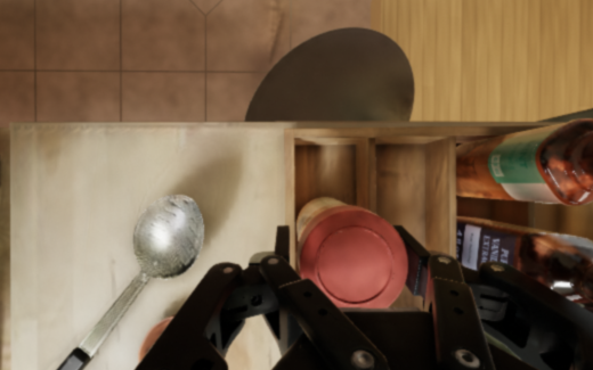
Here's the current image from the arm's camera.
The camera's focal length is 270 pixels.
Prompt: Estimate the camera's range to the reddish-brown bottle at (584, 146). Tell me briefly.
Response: The depth of the reddish-brown bottle at (584, 146) is 14.7 cm.

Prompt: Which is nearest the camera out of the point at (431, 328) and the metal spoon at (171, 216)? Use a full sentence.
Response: Of the point at (431, 328) and the metal spoon at (171, 216), the lower depth value goes to the point at (431, 328).

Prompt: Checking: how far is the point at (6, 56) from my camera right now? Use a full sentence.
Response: The range from the camera to the point at (6, 56) is 112.0 cm.

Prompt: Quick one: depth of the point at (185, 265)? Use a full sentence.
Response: From where the picture was taken, the point at (185, 265) is about 24.2 cm away.

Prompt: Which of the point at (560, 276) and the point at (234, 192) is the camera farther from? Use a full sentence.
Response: Out of the point at (560, 276) and the point at (234, 192), the one further from the camera is the point at (234, 192).

